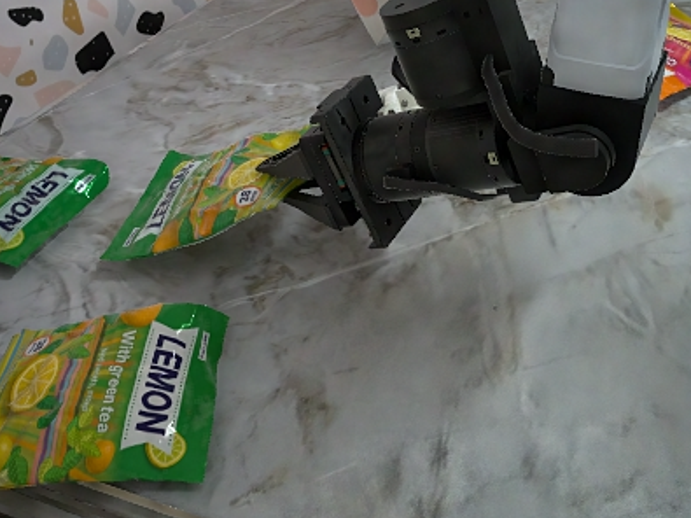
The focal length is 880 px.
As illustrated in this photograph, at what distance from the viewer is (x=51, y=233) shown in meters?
0.70

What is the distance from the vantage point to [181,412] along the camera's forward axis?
52.0 centimetres

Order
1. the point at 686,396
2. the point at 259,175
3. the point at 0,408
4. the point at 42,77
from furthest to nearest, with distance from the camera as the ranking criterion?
the point at 42,77 > the point at 259,175 > the point at 0,408 > the point at 686,396

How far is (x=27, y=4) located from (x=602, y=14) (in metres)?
0.67

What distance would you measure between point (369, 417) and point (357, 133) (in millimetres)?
180

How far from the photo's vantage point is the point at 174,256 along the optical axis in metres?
0.67

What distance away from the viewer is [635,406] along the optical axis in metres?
0.50

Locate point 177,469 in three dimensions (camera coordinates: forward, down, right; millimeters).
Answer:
(491, 116, -92)

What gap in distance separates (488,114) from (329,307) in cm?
17.9

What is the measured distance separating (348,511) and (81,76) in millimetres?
684

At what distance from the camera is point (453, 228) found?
0.66 metres

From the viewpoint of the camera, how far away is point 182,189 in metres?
0.67

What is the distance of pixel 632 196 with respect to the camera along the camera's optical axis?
2.180 feet

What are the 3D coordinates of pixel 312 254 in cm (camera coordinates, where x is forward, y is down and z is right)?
(65.4, -0.3, -2.4)

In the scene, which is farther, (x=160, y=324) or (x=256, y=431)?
(x=160, y=324)

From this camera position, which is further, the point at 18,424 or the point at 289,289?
the point at 289,289

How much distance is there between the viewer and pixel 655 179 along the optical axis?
0.68 meters

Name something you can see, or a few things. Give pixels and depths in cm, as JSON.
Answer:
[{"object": "green snack bag", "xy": [60, 417], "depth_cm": 51.2}]
